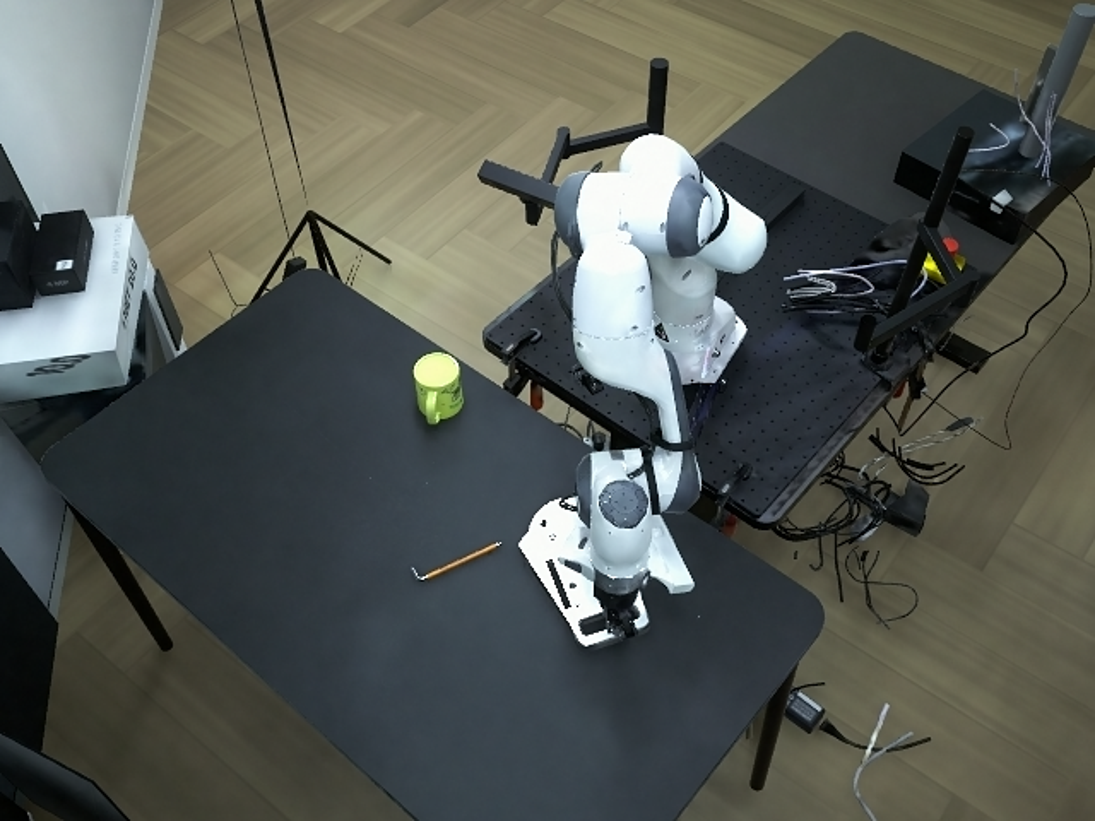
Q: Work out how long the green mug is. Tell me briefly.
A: 0.12 m end to end.
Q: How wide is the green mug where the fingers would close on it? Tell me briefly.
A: It's about 0.08 m across.
